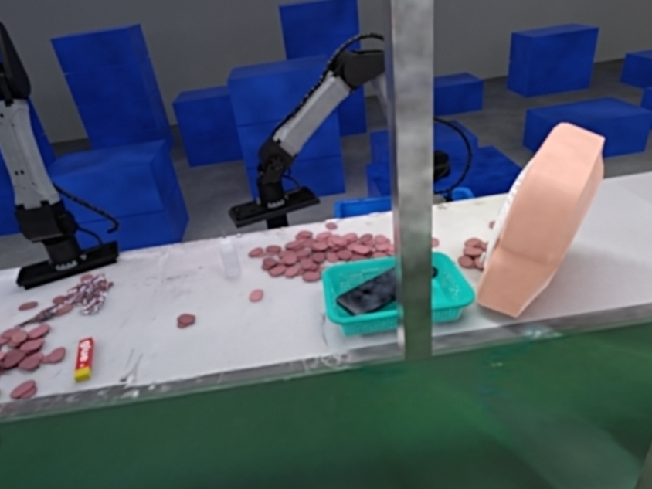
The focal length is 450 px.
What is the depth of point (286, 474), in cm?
51.2
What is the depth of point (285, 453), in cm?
53.5
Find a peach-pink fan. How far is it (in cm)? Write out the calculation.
Position in the image: (523, 273)
Edge pixels: (494, 309), (583, 130)
Size in the image = sqrt((583 - 494)^2 + (309 - 130)^2) = 200 px
Physical size: about 28.3 cm
Distance = focal length * physical size / size in the image = 450 * 28.3 / 200 = 63.7 cm
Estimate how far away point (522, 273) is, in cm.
62.0
